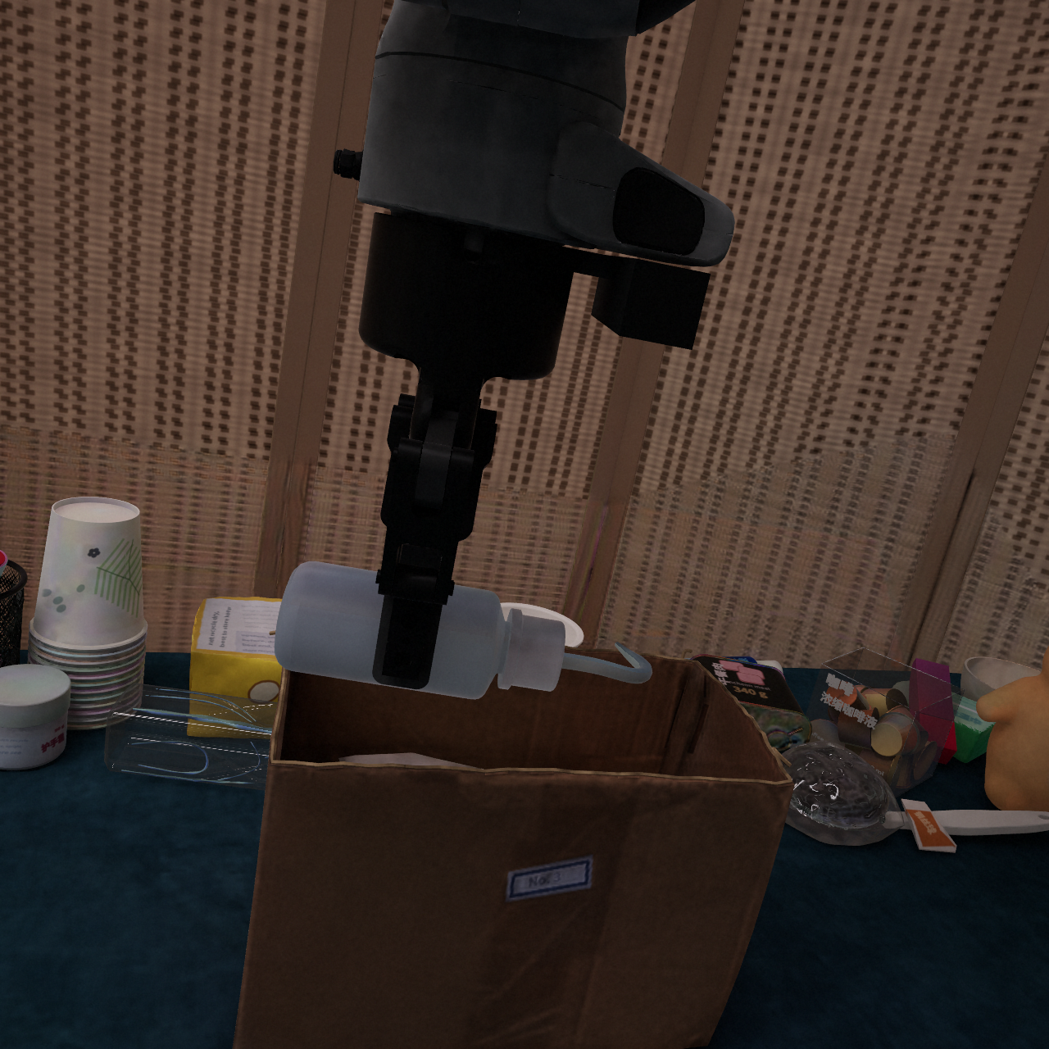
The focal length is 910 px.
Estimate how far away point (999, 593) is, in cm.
121.5
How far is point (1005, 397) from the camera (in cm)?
117.2
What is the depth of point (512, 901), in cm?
39.3
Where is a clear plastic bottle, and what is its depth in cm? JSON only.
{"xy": [225, 739], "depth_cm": 56.2}
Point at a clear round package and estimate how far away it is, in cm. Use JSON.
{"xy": [855, 790], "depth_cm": 64.4}
